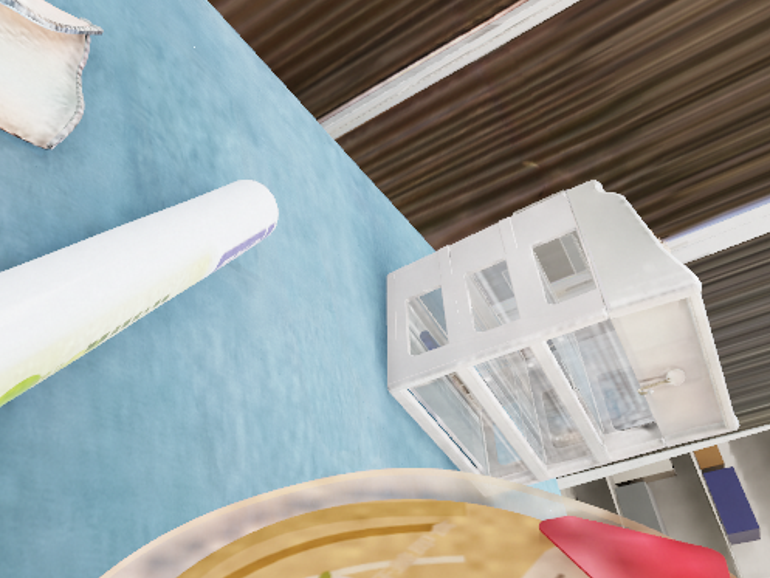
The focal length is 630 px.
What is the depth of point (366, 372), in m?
0.51
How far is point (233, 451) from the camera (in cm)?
32.5
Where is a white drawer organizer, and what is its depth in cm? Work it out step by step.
Pixel: (623, 309)
Edge pixels: (387, 379), (701, 295)
Apparent size = √((701 − 387)² + (379 − 295)²) = 325 px
Physical size ≈ 24.6 cm
Distance from the camera = focal length × physical size / apparent size = 630 × 24.6 / 325 = 47.7 cm
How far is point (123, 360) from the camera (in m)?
0.28
